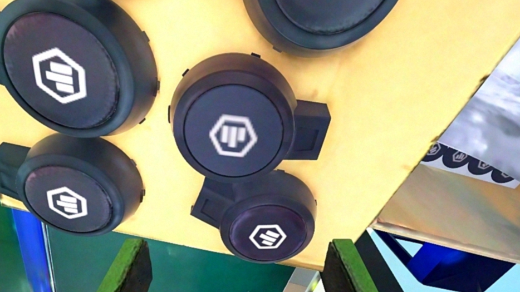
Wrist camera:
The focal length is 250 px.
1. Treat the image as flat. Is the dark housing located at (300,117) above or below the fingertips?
In the image, the dark housing located at (300,117) is above the fingertips.
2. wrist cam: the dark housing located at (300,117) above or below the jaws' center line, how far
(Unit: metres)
Estimate: 0.03 m up.
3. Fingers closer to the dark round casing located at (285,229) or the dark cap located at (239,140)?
It's the dark cap that's closer.
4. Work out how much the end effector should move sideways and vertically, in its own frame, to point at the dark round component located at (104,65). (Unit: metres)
To center the dark round component located at (104,65) on the tool axis, the gripper moves 0.08 m left and 0.07 m up.
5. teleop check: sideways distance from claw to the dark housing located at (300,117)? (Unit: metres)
From here, 0.04 m right.
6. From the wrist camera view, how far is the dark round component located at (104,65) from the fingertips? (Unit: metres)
The gap is 0.13 m.
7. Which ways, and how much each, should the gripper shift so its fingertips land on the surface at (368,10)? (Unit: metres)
Move 0.07 m right, 0.09 m up and 0.07 m forward.
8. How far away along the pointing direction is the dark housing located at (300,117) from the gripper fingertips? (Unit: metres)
Roughly 0.08 m ahead of the tips.
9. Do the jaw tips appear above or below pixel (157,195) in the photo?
In the photo, the jaw tips are below pixel (157,195).
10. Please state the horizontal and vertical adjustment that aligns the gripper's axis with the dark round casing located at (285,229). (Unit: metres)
Aligning the claw with the dark round casing located at (285,229) in gripper coordinates takes 0.04 m right and 0.06 m down.
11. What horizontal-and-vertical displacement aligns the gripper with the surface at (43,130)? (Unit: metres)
Shift it 0.15 m left and 0.02 m up.
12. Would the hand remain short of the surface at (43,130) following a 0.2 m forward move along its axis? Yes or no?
No
